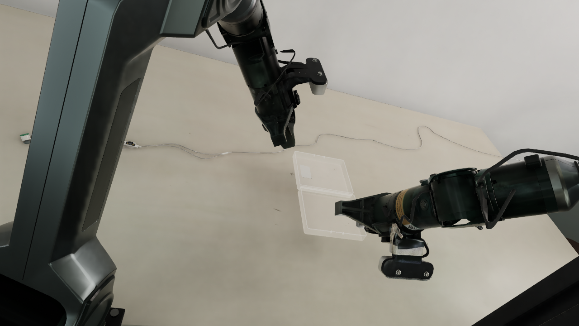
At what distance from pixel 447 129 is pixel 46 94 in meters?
1.098

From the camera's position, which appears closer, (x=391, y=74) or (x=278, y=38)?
(x=278, y=38)

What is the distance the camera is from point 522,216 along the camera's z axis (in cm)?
36.9

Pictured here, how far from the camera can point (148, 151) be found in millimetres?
642

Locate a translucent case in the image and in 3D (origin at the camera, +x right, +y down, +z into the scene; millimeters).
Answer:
(312,174), at (44, 22, 685)

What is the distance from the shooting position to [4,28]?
757mm

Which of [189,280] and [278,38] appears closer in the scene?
[189,280]

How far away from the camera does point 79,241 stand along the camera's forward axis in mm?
259

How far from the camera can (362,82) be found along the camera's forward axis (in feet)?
3.408

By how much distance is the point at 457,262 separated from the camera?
699 mm

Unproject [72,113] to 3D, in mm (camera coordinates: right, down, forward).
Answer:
(-124, -28, 206)

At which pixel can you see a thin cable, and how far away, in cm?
[127,144], 63.3 cm

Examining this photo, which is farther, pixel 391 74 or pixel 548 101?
pixel 548 101

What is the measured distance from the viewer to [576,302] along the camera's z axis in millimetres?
192

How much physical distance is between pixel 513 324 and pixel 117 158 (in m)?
0.283

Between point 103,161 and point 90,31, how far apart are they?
85 millimetres

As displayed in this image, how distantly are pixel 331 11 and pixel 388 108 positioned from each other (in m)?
0.343

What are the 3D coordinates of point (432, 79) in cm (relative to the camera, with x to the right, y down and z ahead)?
(41.7, -24.4, 105.2)

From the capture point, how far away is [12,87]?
2.117 feet
